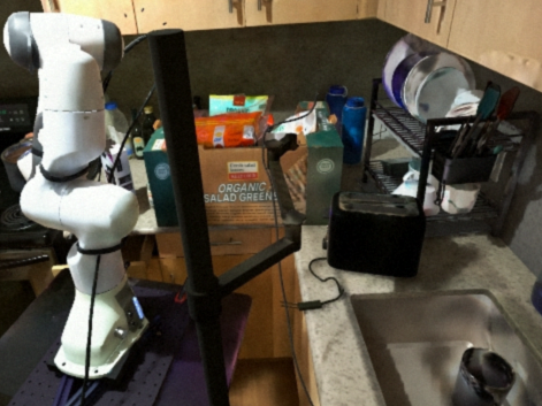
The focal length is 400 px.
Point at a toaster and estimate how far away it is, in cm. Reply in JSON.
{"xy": [382, 226], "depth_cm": 102.8}
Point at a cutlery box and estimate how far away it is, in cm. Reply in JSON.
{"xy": [464, 173], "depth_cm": 100.5}
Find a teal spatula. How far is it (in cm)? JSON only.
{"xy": [482, 109], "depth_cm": 90.4}
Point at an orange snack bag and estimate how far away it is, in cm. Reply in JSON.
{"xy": [242, 127], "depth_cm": 117.1}
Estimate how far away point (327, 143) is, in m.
1.196
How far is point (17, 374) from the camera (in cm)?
91.9
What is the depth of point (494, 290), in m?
1.040
